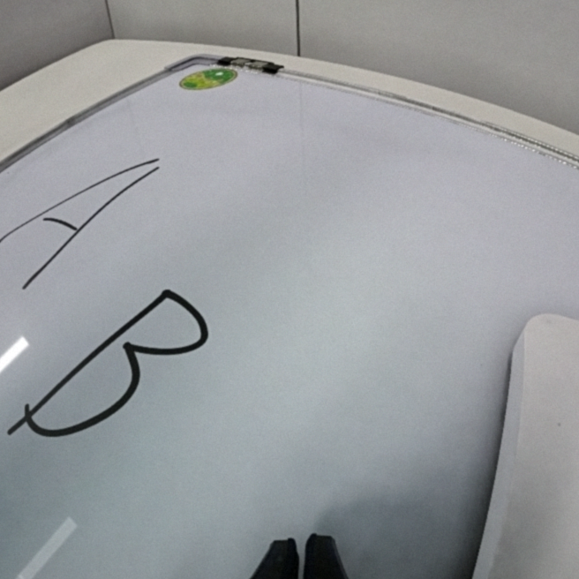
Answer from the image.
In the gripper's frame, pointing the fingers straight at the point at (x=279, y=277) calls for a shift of 16 mm left and 66 mm up.
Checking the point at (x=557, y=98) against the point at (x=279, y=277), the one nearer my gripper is the point at (x=279, y=277).
